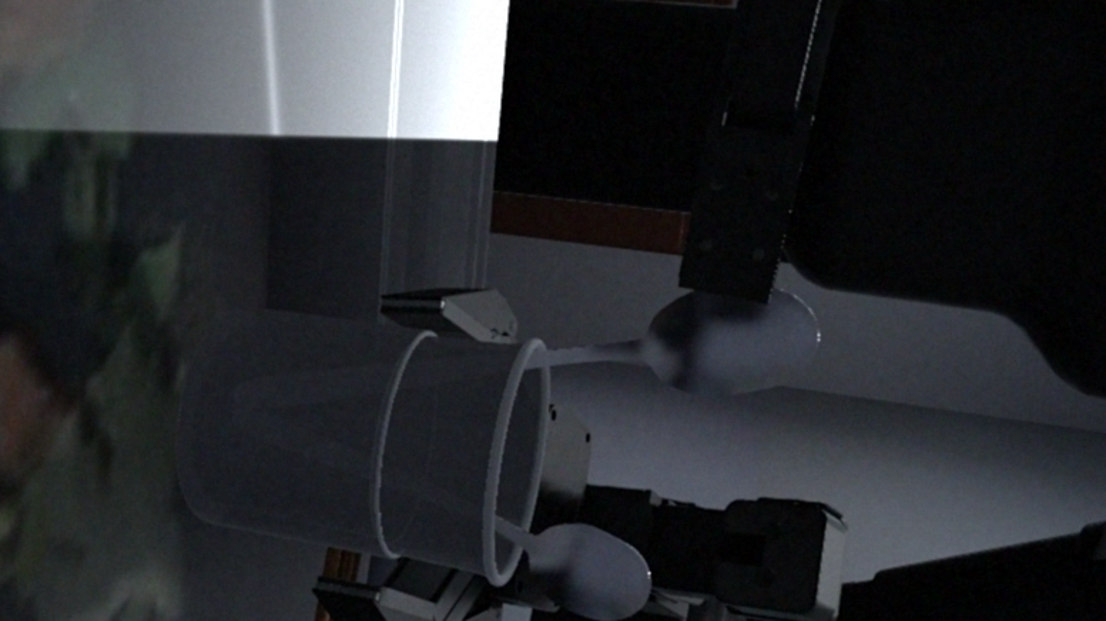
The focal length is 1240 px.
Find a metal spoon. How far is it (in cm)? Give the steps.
Location: (699, 346)
Opposite edges: (553, 349), (817, 340)
Size in pixels = √((817 − 553)² + (349 − 340)²) = 264 px
True size ≈ 8.4 cm
Distance from the camera = focal length × true size ÷ size in pixels = 1240 × 8.4 ÷ 264 = 39.5 cm
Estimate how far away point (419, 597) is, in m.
0.450
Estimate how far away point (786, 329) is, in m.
0.377
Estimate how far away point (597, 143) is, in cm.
92.2
